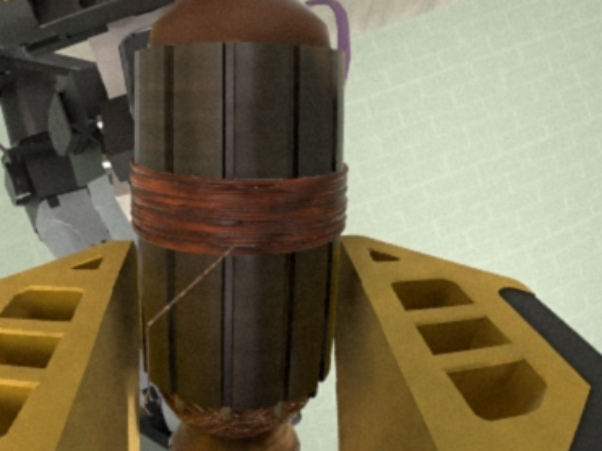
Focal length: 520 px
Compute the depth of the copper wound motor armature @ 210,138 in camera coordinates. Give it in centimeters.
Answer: 6.5
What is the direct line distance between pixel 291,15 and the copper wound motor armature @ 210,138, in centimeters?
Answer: 2.0
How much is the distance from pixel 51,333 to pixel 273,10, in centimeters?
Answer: 5.2
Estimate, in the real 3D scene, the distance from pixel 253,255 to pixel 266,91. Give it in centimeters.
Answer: 2.2
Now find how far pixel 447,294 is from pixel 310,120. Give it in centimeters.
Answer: 3.6
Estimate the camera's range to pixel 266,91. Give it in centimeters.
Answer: 6.4
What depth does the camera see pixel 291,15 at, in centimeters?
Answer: 6.6
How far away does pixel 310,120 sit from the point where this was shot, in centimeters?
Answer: 6.8
